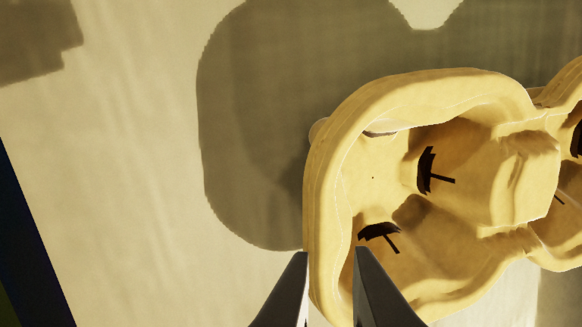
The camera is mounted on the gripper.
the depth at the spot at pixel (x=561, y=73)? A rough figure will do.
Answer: ~21cm.
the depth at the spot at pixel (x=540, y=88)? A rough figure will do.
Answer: ~23cm.
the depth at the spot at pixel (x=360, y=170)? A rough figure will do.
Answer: ~22cm.
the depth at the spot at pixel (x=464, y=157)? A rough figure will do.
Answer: ~21cm.
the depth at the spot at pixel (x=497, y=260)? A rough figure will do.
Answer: ~22cm.
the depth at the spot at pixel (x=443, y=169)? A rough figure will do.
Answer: ~22cm.
